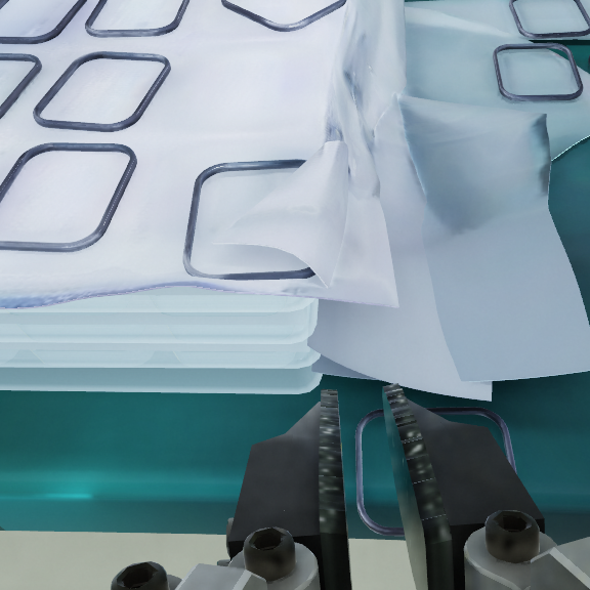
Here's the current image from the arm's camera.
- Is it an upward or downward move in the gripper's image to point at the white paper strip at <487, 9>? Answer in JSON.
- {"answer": "up"}
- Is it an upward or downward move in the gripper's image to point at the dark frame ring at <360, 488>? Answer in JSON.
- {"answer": "down"}
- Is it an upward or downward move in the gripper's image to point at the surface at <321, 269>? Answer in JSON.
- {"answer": "up"}
